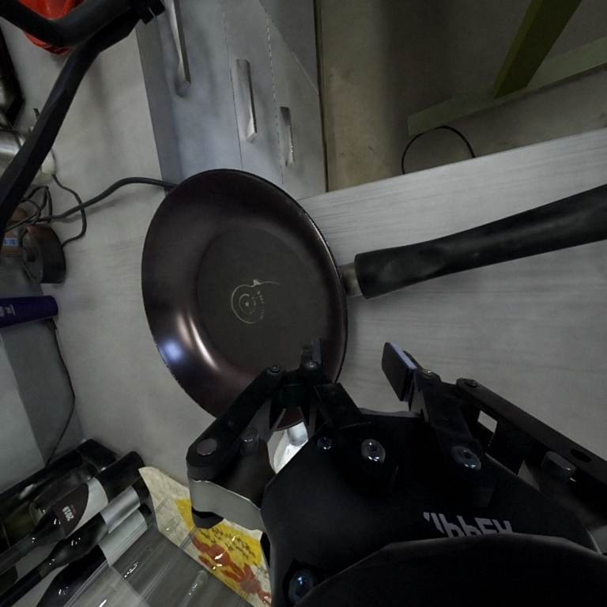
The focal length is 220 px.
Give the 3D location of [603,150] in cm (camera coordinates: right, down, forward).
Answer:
(20.6, -10.5, 15.4)

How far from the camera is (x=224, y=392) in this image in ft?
1.11

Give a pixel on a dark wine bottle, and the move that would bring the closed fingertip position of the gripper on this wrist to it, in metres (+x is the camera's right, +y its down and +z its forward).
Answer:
(103, 484), offset (-0.498, 0.381, 0.352)

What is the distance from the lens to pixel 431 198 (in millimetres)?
202

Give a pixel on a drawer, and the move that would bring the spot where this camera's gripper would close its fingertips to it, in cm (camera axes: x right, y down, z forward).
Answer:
[303, 143], offset (-3.7, -63.4, 67.3)

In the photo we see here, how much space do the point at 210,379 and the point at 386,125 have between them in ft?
3.85

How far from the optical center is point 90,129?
0.41 metres

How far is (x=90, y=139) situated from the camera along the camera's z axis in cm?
41.6

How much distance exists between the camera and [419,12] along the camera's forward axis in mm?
837

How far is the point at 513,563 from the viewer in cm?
2.9

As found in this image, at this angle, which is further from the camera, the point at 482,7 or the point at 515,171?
the point at 482,7

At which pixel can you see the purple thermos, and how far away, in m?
(13, 306), 0.570 m

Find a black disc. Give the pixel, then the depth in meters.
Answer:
(47,262), 0.535 meters

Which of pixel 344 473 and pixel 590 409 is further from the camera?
pixel 590 409

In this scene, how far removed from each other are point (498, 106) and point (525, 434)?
1196 millimetres

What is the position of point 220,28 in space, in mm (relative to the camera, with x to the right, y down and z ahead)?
(-180, -595, 484)

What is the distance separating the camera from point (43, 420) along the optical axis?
68.0 cm

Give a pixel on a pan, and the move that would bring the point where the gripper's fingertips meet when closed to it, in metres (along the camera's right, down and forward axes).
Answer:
(246,264), offset (-0.112, -0.088, 0.137)

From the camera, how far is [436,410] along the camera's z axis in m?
0.08

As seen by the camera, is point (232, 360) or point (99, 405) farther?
point (99, 405)

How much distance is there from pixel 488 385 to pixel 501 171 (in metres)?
0.18

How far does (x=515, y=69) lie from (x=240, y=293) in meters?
1.01
